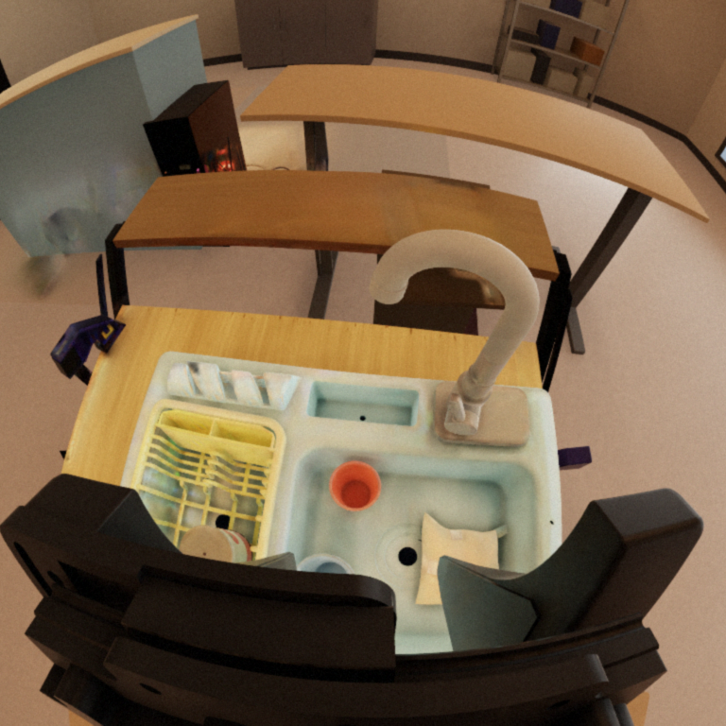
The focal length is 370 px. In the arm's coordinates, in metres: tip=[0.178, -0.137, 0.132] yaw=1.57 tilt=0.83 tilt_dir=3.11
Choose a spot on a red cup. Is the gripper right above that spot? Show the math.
Red cup: pixel (355, 483)
Spot straight below the gripper: (362, 554)
Offset right in the picture ~ -0.008 m
Offset up in the picture ~ 0.067 m
Picture right, in the arm's axes = (cos(yaw), sin(yaw)) = (cos(1.57), sin(1.57)) = (0.001, 1.000)
Picture up, in the arm's axes = (-sin(yaw), cos(yaw)) = (-1.000, 0.001)
Move = offset right * picture right + offset up * picture up = -0.008 * (0.001, 1.000) + 0.067 * (-1.000, 0.001) = (-0.067, -0.008) m
Goal = tip + move = (0.178, -0.137) + (-0.067, -0.008) = (0.111, -0.145) m
Distance to move = sqrt((-0.067)**2 + (-0.008)**2) = 0.067 m
Lined up (within 0.02 m)? 0.067 >= 0.02, so no
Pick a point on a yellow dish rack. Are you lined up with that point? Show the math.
Yellow dish rack: pixel (186, 432)
Spot straight below the gripper: (362, 554)
Offset right in the picture ~ -0.156 m
Offset up in the picture ~ 0.089 m
Picture right, in the arm's axes = (cos(yaw), sin(yaw)) = (cos(1.57), sin(1.57)) = (0.001, 1.000)
Picture up, in the arm's axes = (-sin(yaw), cos(yaw)) = (-1.000, 0.001)
Move = offset right * picture right + offset up * picture up = -0.156 * (0.001, 1.000) + 0.089 * (-1.000, 0.001) = (-0.089, -0.156) m
Goal = tip + move = (0.178, -0.137) + (-0.089, -0.156) = (0.089, -0.293) m
Distance to move = sqrt((-0.089)**2 + (-0.156)**2) = 0.180 m
Lined up (within 0.02 m)? 0.180 >= 0.02, so no
